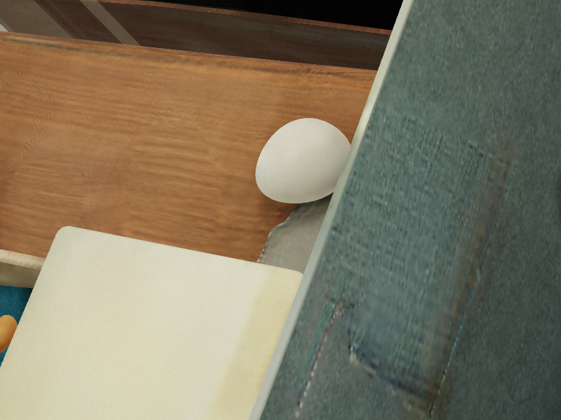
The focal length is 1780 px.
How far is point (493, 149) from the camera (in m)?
0.937
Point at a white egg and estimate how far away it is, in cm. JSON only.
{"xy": [299, 165], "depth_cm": 95.6}
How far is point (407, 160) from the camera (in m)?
0.870
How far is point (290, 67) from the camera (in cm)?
104.1
